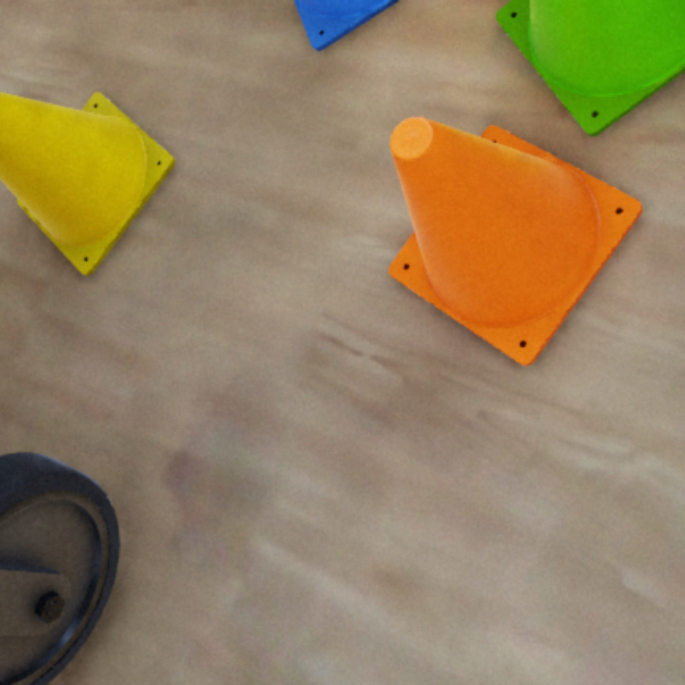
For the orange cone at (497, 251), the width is 0.129 m.
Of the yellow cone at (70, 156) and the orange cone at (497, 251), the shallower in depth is the orange cone.
